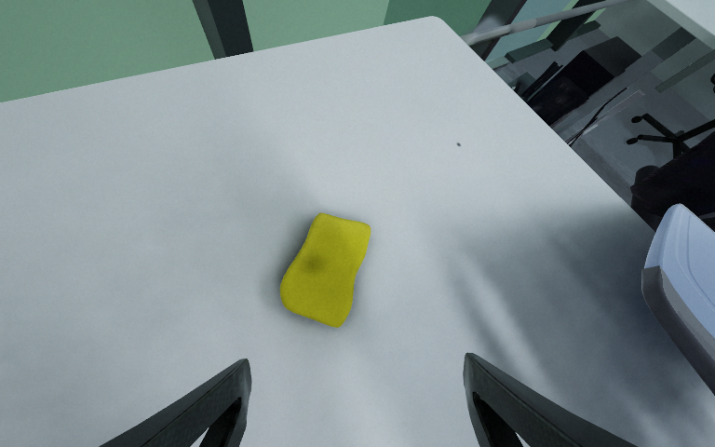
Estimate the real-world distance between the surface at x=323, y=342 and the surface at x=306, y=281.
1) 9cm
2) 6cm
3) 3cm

2) 6cm

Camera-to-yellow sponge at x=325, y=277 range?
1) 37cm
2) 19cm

2) 19cm

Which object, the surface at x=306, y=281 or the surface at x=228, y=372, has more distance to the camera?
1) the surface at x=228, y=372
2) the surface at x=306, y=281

2) the surface at x=306, y=281

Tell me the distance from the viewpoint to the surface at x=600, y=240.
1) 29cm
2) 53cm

1) 29cm

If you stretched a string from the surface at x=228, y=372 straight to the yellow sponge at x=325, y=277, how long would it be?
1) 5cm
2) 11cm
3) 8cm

2) 11cm

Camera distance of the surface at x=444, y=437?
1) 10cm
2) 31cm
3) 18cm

3) 18cm

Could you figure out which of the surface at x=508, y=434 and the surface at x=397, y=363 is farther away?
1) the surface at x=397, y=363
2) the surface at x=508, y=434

1) the surface at x=397, y=363

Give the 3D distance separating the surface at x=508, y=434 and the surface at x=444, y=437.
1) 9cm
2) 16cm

2) 16cm

